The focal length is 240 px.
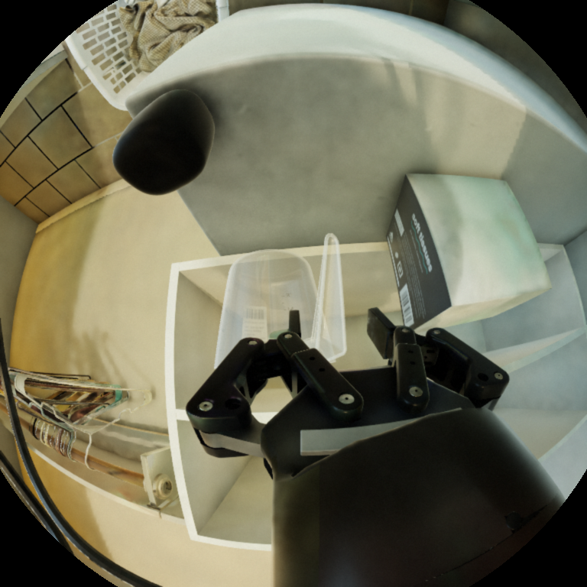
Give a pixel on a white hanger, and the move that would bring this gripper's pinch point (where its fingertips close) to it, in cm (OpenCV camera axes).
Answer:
(83, 427), offset (-56.1, 32.1, 18.5)

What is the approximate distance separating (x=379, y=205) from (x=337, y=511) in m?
0.231

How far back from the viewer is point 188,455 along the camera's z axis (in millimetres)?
222

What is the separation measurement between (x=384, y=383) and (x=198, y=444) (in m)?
0.289

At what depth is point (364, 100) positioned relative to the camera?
0.104 metres

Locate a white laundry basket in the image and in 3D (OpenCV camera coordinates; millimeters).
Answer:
(123, 94), at (-521, -610, 398)

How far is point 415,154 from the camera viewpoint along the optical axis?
14.3 cm

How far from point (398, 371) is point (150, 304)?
31.92 inches

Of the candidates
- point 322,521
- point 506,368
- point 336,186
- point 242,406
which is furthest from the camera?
point 506,368

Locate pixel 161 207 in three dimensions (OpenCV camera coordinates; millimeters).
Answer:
(-549, -358, 832)

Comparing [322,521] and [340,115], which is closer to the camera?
[322,521]

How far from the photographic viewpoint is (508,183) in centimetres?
15.2

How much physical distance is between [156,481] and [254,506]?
9.37 inches

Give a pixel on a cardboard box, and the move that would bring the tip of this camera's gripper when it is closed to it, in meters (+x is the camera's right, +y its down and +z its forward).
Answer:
(442, 242), offset (0.075, -0.055, -0.033)

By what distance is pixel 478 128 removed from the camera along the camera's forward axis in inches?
4.15

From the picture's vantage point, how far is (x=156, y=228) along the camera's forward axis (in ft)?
2.622

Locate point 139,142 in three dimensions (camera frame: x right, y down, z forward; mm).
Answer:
(-69, -68, 74)

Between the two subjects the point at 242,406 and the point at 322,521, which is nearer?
the point at 322,521

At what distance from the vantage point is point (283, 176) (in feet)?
0.551

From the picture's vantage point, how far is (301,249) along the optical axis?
0.914ft
